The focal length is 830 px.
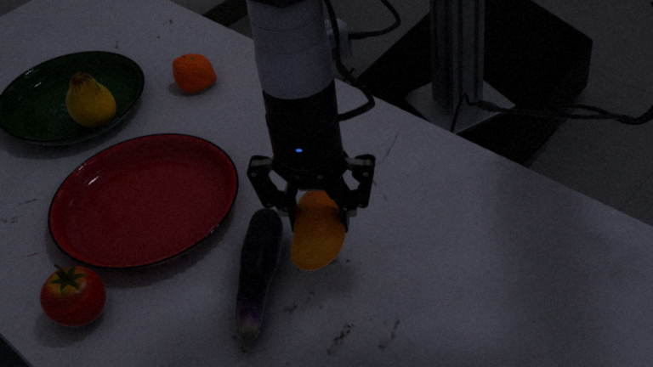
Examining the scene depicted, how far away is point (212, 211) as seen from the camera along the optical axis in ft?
3.561

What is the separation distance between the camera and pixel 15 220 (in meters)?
1.119

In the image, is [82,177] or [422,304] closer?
[422,304]

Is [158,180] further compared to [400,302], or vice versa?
[158,180]

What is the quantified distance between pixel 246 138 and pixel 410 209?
0.278 meters

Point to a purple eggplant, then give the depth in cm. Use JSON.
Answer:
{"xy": [255, 282], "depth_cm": 95.2}

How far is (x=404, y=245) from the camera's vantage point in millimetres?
1009

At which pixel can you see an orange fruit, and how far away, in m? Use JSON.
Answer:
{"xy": [191, 76], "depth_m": 1.263}

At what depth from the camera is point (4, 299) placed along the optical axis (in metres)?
1.017

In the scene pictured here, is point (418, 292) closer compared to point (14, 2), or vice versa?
point (418, 292)

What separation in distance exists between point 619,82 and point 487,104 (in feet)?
3.693

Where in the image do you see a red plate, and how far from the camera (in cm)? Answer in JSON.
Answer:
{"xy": [188, 194], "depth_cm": 110.8}

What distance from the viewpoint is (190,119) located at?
1.239m

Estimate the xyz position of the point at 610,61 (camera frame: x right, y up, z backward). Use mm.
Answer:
(740, 318, -2178)

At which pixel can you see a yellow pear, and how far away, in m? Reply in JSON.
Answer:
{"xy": [86, 98], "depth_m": 1.193}

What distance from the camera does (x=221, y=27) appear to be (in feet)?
4.645

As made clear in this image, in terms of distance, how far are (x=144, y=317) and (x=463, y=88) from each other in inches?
39.63

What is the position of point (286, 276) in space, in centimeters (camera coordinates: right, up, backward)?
(-4.8, -11.1, -99.4)

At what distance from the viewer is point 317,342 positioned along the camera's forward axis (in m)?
0.919

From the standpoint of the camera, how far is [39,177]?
1.179 m

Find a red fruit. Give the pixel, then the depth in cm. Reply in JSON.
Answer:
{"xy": [59, 292], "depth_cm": 93.8}

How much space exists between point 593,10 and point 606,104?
1.408 ft
